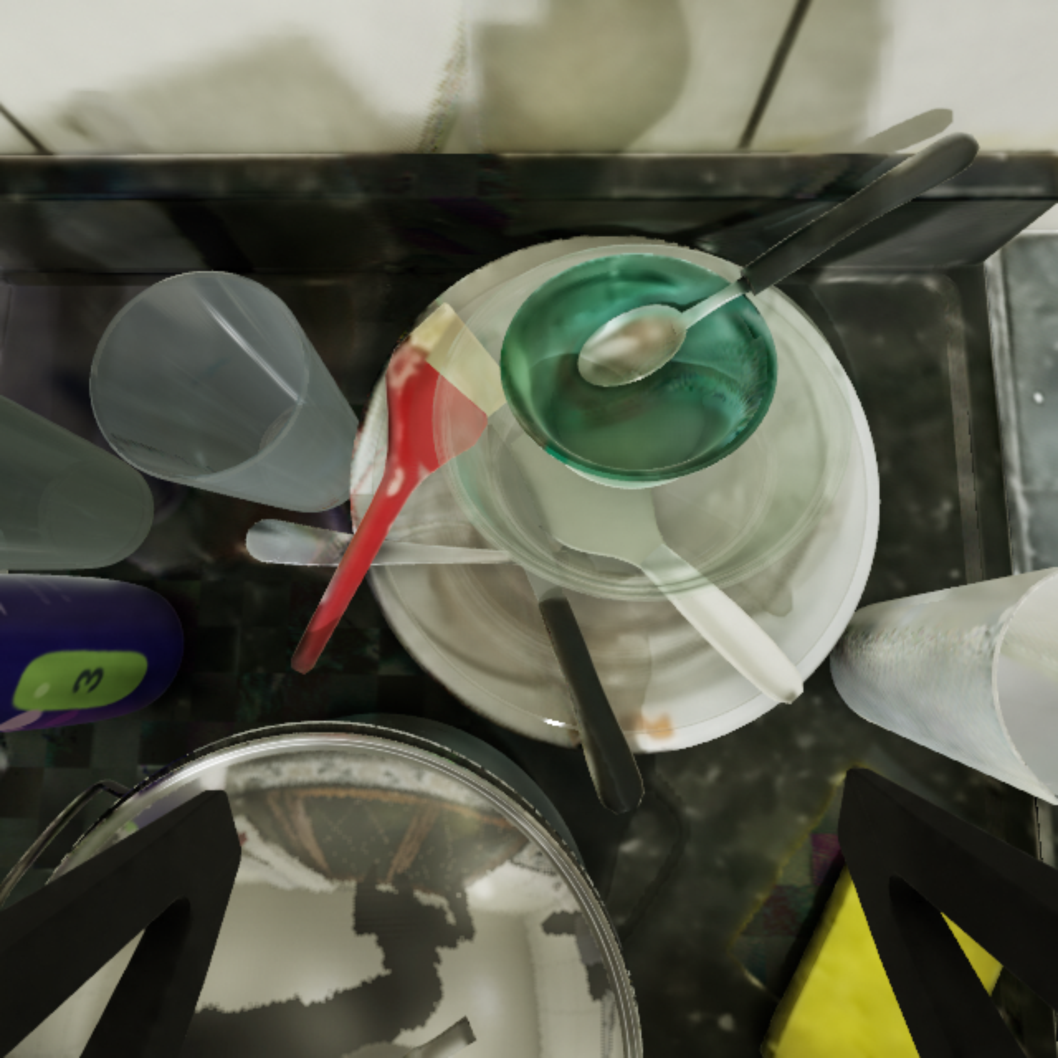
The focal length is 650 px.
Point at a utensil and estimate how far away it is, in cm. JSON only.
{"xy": [275, 546], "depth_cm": 29.8}
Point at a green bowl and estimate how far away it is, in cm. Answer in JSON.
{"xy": [605, 427], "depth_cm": 32.4}
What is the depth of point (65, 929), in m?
0.069
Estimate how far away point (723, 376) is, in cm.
31.3
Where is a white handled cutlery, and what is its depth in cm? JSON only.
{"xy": [741, 633], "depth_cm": 29.3}
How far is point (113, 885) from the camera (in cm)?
7.6
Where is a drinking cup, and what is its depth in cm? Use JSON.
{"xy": [252, 407], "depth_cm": 35.3}
